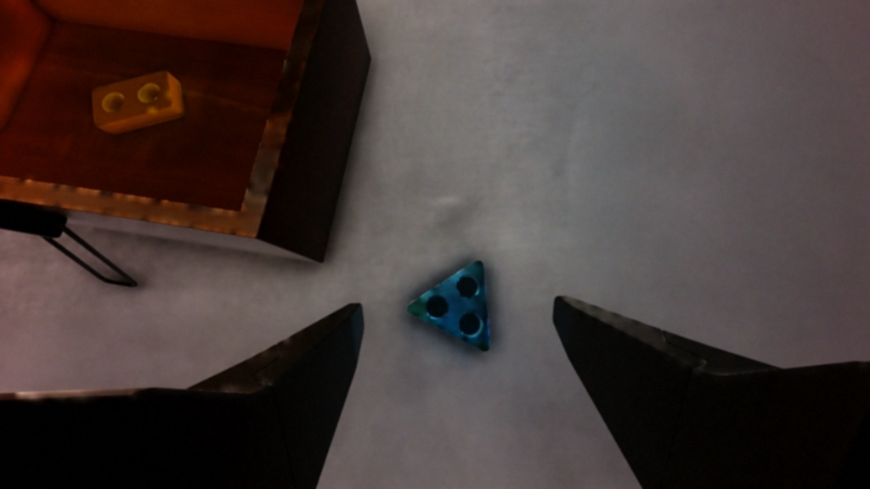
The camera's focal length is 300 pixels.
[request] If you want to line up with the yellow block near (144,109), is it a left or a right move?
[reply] Hmm, left.
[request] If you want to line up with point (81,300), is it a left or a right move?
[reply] Hmm, left.
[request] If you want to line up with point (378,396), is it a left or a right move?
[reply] Hmm, left.
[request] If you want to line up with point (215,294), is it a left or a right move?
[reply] Hmm, left.
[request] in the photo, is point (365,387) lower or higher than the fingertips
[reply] Point (365,387) is lower in the photo.
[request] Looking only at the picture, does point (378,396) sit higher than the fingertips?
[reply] No.
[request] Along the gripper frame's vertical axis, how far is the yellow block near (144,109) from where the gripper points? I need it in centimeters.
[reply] Go 8 cm up.
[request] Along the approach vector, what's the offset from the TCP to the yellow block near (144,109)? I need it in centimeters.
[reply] 10 cm ahead.
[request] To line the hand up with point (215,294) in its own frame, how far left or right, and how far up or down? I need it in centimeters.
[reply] You'd move 13 cm left and 2 cm down.
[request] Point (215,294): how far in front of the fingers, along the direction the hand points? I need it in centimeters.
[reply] That'd be 6 cm.
